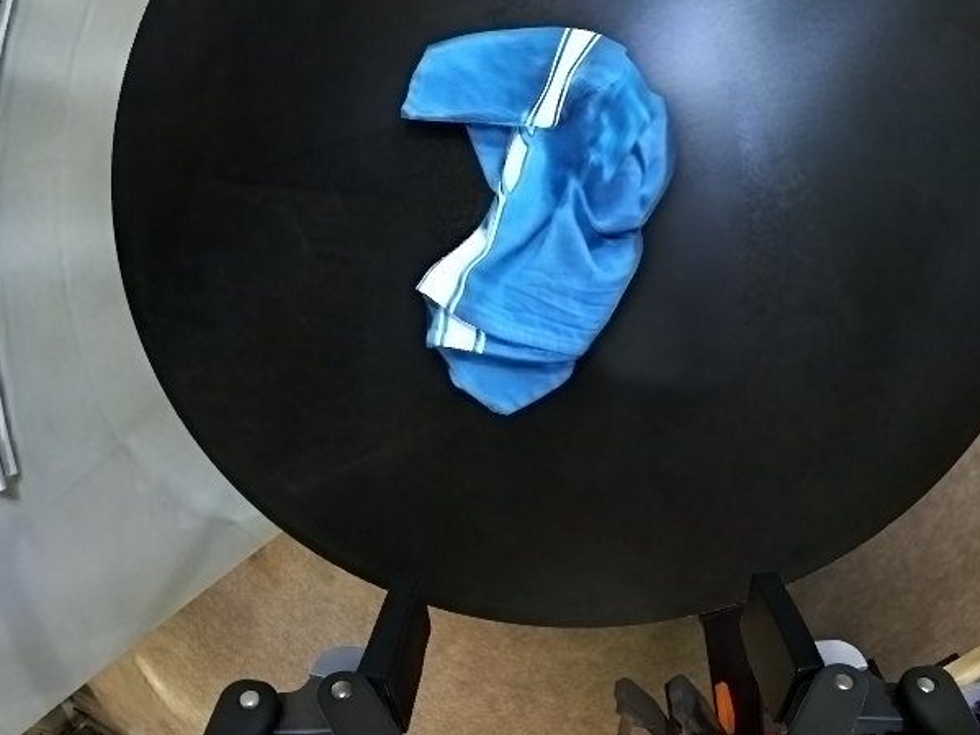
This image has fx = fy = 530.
How far from the tips of my gripper is the blue kitchen towel at (568, 117)?
=> 32.6 cm
How far must I translate sideways so my jaws align with the spot at (606, 7)?
=> right by 2.7 cm
Robot, is the spot at (673, 67) under 90 cm from your finger tips?
=> yep
